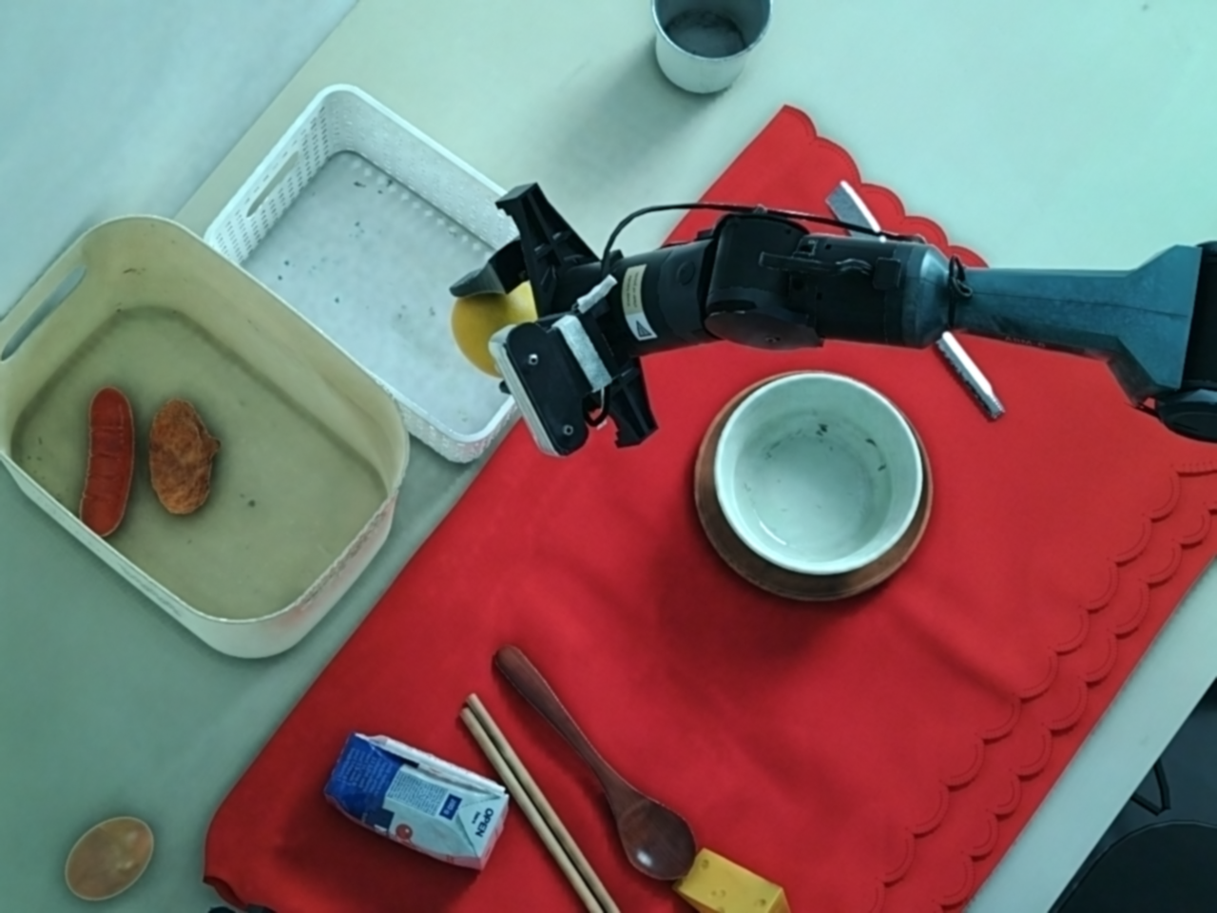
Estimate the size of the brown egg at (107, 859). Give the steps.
Actual span: about 5.9 cm
Edges: (74, 893), (144, 823)
Span in the image = sqrt((144 - 74)^2 + (893 - 823)^2) = 99 px
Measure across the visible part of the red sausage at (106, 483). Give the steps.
Actual span: about 9.4 cm
Edges: (101, 536), (116, 389)
Span in the image = sqrt((116 - 101)^2 + (536 - 389)^2) = 148 px
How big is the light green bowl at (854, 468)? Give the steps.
Actual span: about 12.8 cm
Edges: (714, 474), (922, 474)
Span in the image = 922 - 714 = 208 px
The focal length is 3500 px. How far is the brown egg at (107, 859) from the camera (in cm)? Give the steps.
Depth = focal length * actual span / span in the image = 3500 * 5.9 / 99 = 208.6 cm
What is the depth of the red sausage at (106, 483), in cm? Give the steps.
Depth = focal length * actual span / span in the image = 3500 * 9.4 / 148 = 222.3 cm
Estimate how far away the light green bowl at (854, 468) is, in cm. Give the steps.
Depth = focal length * actual span / span in the image = 3500 * 12.8 / 208 = 215.4 cm
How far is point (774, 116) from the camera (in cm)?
226.8
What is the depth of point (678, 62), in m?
2.24
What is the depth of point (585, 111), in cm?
227.8
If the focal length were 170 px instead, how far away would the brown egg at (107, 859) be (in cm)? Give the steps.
Depth = focal length * actual span / span in the image = 170 * 5.9 / 99 = 10.1 cm
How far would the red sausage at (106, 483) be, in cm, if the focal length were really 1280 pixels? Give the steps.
Depth = focal length * actual span / span in the image = 1280 * 9.4 / 148 = 81.3 cm
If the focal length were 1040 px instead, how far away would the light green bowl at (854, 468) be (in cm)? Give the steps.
Depth = focal length * actual span / span in the image = 1040 * 12.8 / 208 = 64.0 cm
